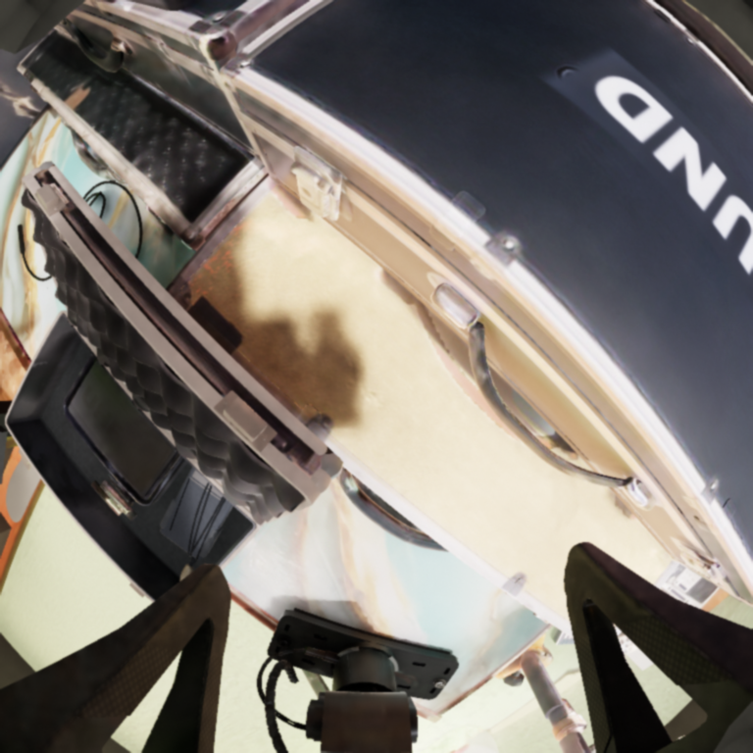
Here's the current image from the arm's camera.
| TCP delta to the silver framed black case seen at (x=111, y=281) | 130 mm left, 65 mm up, 95 mm forward |
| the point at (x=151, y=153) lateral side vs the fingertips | left |
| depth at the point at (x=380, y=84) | 133 mm |
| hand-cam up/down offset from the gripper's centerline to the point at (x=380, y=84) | 145 mm up |
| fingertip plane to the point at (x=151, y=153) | 242 mm |
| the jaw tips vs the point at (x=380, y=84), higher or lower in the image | lower |
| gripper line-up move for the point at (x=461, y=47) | 34 mm right, 171 mm up |
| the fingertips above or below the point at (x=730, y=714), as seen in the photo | above |
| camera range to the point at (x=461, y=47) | 131 mm |
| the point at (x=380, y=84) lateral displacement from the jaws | 3 mm left |
